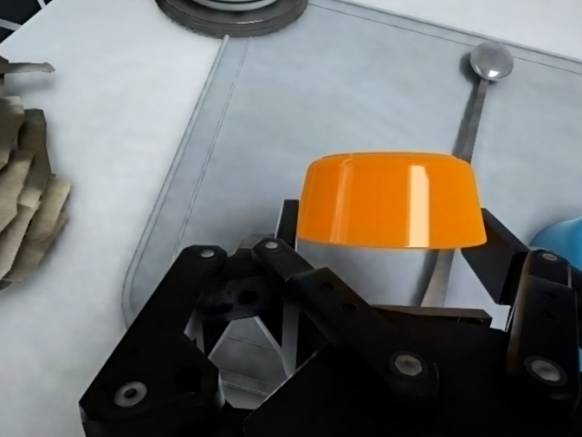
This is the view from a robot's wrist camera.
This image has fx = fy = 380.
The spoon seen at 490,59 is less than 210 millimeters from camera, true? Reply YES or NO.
NO
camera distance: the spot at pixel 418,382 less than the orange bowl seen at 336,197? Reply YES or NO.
YES
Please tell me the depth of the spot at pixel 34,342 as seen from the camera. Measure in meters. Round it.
The spot at pixel 34,342 sits about 0.20 meters away.
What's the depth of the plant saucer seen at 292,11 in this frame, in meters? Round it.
Roughly 0.34 meters.
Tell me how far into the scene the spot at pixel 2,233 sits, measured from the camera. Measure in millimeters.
Its depth is about 195 millimeters.
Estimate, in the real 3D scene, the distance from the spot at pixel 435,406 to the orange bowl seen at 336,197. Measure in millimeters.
approx 72 millimeters
